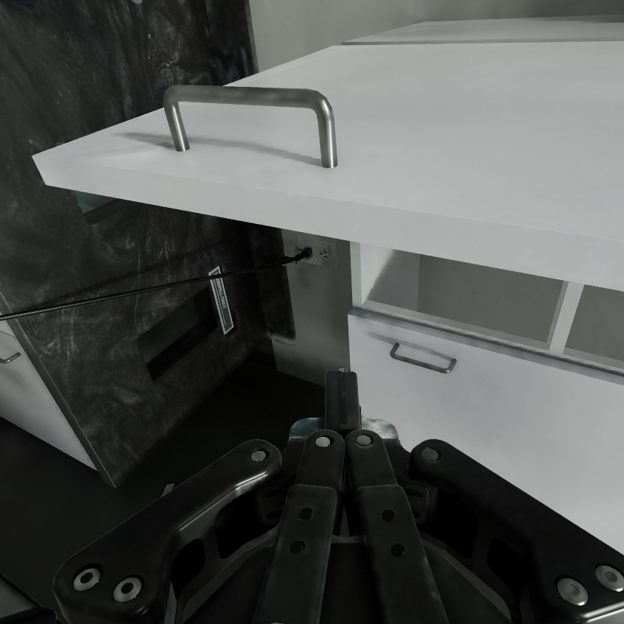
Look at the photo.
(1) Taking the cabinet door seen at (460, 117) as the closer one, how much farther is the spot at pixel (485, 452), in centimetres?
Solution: 51.8 cm
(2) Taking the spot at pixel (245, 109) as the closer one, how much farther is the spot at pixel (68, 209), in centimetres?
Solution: 46.7 cm
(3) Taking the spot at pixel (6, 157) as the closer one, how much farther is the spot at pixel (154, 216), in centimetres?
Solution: 25.6 cm
